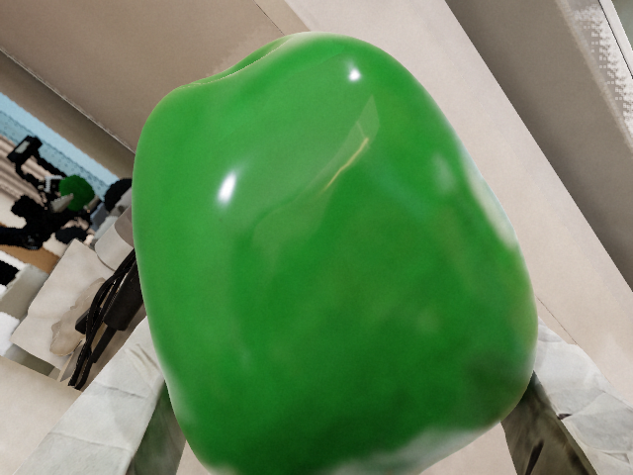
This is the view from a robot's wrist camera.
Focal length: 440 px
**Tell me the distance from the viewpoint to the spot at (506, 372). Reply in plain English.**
Along the camera's viewing axis, the spot at (506, 372) is 0.072 meters out.

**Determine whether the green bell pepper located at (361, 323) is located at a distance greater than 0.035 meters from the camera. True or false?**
True

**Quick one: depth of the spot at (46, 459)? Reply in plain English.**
The camera sees the spot at (46, 459) at a depth of 0.066 meters.

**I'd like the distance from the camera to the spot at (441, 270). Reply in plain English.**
The estimated depth of the spot at (441, 270) from the camera is 0.062 meters.

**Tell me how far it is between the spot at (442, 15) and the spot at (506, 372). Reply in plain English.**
The distance from the spot at (442, 15) to the spot at (506, 372) is 0.188 meters.

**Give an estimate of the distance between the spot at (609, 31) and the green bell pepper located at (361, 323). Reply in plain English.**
The spot at (609, 31) and the green bell pepper located at (361, 323) sit about 0.265 meters from each other.

